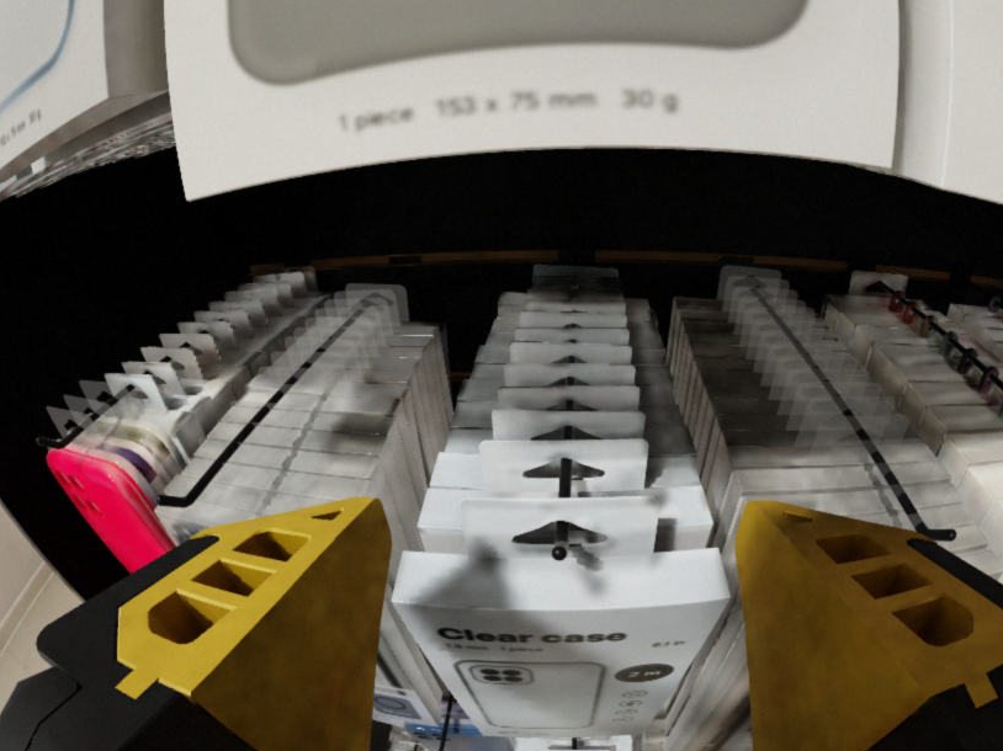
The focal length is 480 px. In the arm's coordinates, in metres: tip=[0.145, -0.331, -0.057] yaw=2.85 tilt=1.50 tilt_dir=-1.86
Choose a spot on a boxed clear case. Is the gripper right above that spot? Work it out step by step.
Boxed clear case: pixel (569, 658)
Going straight down, the gripper lands at: (564, 608)
Gap right in the image ≈ 0.002 m
Gap up in the image ≈ 0.002 m
Image right, in the arm's axes = (cos(yaw), sin(yaw)) = (cos(2.85), sin(2.85)) = (-0.958, 0.287)
Image up, in the arm's axes = (-sin(yaw), cos(yaw)) = (-0.287, -0.958)
Move = gap right × image right + gap up × image up = 0.002 × (-0.958, 0.287) + 0.002 × (-0.287, -0.958) = (-0.002, -0.001) m
New position = tip + move = (0.145, -0.331) + (-0.002, -0.001) = (0.143, -0.332) m
Length of the move = √((-0.002)² + (-0.001)²) = 0.002 m
Lined up (within 0.02 m)? 0.002 < 0.02, so yes
